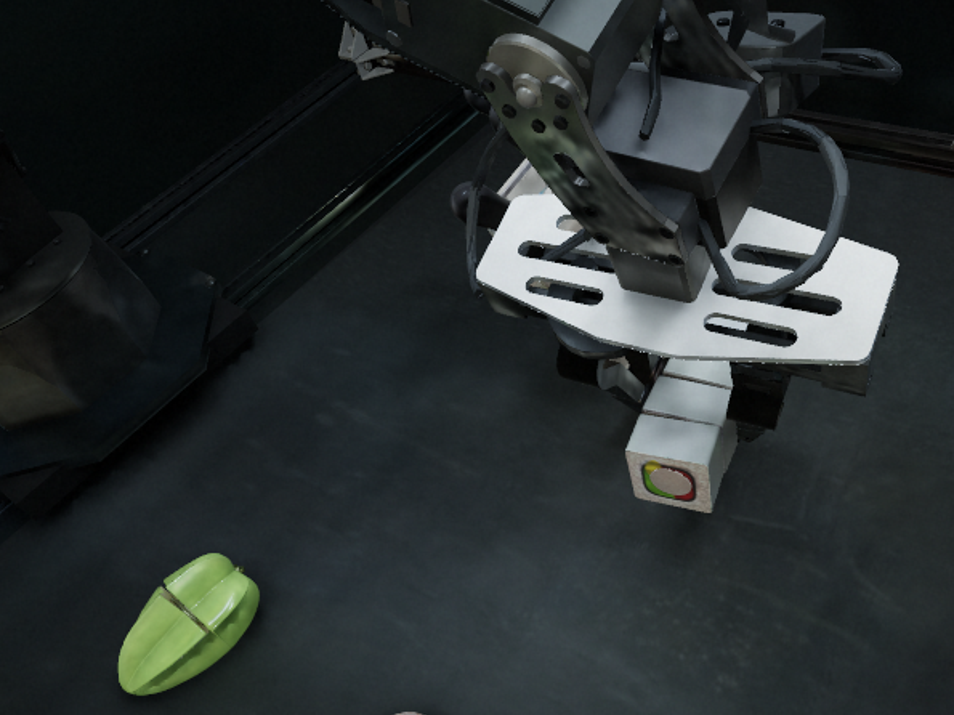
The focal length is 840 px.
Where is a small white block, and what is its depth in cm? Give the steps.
Position in the image: (691, 483)
Edge pixels: (625, 454), (722, 471)
Size in the image = √((722 - 625)² + (471 - 454)²) = 98 px
Actual size ≈ 4.6 cm
Distance from the camera = focal length · actual size / size in the image = 840 · 4.6 / 98 = 39.4 cm
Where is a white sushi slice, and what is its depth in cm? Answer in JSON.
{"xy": [685, 395], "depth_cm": 37.6}
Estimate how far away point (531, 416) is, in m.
0.500
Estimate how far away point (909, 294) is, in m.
0.498
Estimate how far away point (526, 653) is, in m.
0.403
